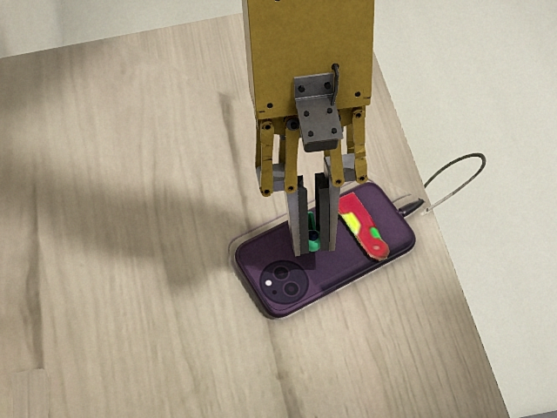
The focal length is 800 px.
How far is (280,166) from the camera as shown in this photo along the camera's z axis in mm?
619

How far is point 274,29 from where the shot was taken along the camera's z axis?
51.3 cm

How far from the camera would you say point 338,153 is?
59.2 centimetres

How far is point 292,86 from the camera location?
543 mm

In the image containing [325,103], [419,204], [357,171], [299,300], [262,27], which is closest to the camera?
[262,27]

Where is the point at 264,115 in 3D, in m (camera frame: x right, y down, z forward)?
(-0.010, -0.065, 0.555)

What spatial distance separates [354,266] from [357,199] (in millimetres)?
65

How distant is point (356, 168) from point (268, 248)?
0.131 meters

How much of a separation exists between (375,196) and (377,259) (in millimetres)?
67

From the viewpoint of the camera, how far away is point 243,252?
2.272 ft

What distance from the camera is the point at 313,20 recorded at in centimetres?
51.4

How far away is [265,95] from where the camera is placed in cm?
54.4

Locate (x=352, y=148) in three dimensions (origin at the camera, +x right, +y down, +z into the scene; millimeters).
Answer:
(58, -47, 627)

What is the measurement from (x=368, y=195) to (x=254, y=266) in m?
0.127

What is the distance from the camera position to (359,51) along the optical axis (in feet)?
1.752

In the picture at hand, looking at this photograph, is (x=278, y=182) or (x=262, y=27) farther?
(x=278, y=182)

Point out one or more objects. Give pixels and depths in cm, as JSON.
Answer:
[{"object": "thin grey cable", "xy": [455, 161], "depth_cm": 82.2}]

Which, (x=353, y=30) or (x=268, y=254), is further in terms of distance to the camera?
(x=268, y=254)
